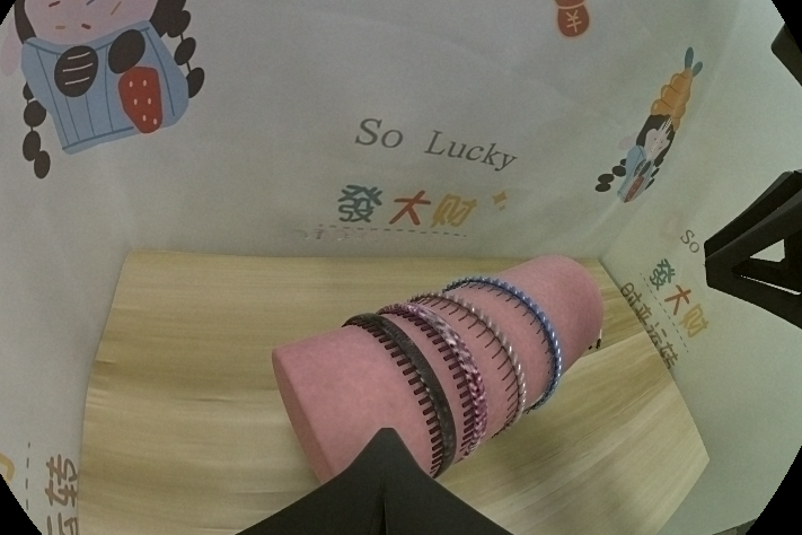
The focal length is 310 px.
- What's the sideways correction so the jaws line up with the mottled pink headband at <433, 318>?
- Right 2.5 centimetres.
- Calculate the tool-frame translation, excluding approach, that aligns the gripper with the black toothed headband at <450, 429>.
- Right 3.0 centimetres, down 3.5 centimetres.
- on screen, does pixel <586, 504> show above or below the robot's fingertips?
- Below.
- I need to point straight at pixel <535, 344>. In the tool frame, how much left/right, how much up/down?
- Right 9.6 centimetres, down 1.3 centimetres.
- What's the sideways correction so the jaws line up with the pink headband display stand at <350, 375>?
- Left 1.9 centimetres.
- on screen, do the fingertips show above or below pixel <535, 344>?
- Below.
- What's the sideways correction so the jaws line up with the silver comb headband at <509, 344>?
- Right 7.1 centimetres.
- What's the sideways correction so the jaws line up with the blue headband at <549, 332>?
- Right 10.9 centimetres.
